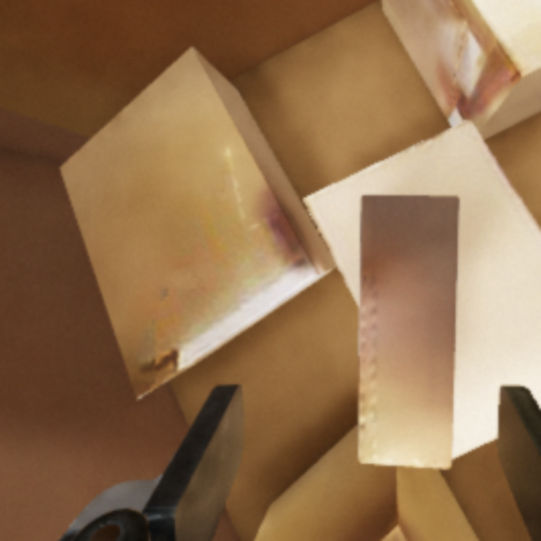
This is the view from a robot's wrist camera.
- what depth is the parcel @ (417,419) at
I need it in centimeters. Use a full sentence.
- Looking through the camera, the parcel @ (417,419) is about 19 cm away.
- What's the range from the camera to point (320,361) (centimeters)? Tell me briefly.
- Point (320,361) sits 45 cm from the camera.
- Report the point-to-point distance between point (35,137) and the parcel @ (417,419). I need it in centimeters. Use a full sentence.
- In the real scene, point (35,137) and the parcel @ (417,419) are separated by 45 cm, point to point.
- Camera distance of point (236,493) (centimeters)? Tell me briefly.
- Point (236,493) appears at a camera distance of 48 cm.
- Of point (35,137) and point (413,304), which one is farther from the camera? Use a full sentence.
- Between point (413,304) and point (35,137), the one lying at greater depth is point (35,137).
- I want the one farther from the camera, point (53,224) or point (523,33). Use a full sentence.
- Looking at point (53,224) and point (523,33), the one further back is point (53,224).
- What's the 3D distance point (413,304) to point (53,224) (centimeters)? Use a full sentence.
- The actual distance between point (413,304) and point (53,224) is close to 41 cm.
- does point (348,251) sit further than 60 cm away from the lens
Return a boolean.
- false
